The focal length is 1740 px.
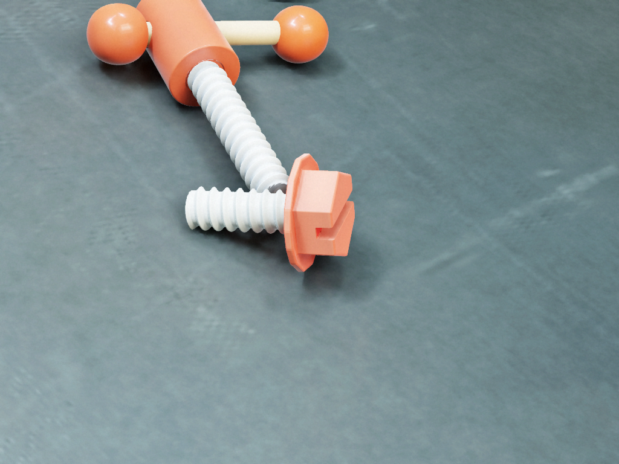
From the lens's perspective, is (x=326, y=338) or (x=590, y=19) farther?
(x=590, y=19)

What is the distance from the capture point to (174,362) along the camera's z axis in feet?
1.530

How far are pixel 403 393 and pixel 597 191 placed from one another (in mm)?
131

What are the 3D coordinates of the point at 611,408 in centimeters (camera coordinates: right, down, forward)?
(8.6, 5.0, 49.4)

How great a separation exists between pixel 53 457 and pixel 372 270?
12.6 cm

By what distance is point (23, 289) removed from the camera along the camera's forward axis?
1.556 ft

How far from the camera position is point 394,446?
1.517ft

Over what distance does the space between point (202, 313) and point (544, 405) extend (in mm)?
99

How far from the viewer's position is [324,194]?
1.604 feet

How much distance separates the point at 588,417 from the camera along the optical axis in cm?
48.9

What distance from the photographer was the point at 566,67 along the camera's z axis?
0.629m

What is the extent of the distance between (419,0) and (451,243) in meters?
0.138

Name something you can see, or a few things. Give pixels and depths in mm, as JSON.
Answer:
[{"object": "red headed bolt", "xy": [318, 193], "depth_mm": 489}]

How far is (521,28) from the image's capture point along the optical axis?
0.643m

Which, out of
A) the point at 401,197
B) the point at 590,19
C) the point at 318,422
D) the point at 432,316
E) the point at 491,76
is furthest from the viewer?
the point at 590,19

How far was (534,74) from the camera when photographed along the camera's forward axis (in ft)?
2.035

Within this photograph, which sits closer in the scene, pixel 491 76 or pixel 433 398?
pixel 433 398

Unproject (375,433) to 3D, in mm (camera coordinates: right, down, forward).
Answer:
(18, 54, 464)
